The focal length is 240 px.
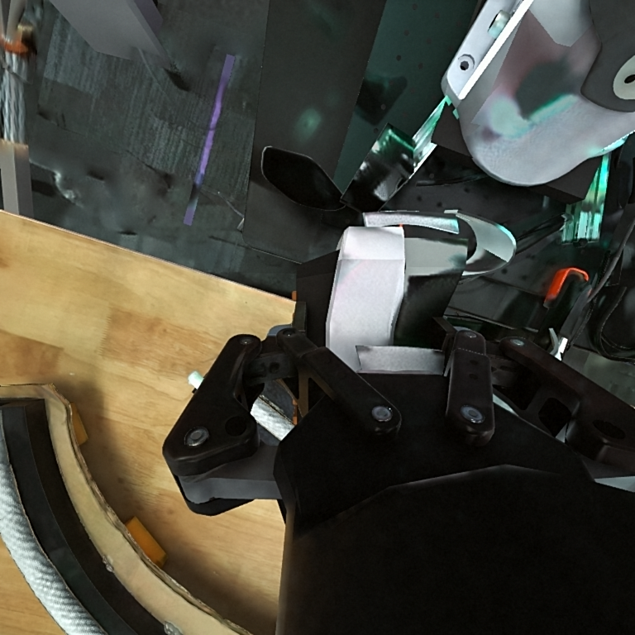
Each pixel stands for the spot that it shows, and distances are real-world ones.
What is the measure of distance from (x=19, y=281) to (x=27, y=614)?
48.1 centimetres

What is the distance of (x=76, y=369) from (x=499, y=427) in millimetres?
447

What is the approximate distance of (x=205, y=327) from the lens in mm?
315

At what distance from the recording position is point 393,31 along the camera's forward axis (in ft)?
0.851

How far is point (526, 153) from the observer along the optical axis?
0.214 meters

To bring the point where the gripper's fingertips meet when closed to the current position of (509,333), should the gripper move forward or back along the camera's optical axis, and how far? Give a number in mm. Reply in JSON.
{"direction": "forward", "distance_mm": 172}

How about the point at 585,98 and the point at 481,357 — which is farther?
the point at 585,98

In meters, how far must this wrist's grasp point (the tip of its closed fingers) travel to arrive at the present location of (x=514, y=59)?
0.222

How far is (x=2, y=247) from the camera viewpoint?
305 mm

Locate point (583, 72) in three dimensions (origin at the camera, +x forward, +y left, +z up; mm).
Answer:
(155, -169, 156)

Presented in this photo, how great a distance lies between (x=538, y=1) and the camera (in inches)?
6.21

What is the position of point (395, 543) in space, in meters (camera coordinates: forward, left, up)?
(0.031, -0.010, -0.029)

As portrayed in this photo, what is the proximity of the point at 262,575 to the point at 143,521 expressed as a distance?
0.185 m

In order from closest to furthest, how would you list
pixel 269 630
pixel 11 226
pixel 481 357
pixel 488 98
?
pixel 481 357, pixel 488 98, pixel 11 226, pixel 269 630

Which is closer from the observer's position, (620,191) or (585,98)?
(585,98)

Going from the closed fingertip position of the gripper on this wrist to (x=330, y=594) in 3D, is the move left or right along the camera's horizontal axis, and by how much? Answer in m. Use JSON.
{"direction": "left", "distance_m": 0.026}

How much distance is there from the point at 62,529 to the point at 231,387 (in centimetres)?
37.6

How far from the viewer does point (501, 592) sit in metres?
0.024

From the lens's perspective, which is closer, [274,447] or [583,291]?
[274,447]

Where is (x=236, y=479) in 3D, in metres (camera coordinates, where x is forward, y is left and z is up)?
(0.063, 0.021, -0.042)

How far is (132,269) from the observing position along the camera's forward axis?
0.308 metres

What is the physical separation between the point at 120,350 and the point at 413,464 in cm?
38.1

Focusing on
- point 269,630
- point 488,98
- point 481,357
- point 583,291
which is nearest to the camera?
point 481,357

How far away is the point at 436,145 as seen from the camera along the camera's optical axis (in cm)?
24.5

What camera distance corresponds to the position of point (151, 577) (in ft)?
0.949

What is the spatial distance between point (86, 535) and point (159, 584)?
104 millimetres

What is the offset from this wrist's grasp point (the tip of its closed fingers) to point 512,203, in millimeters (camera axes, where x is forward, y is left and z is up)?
(117, -198, 127)
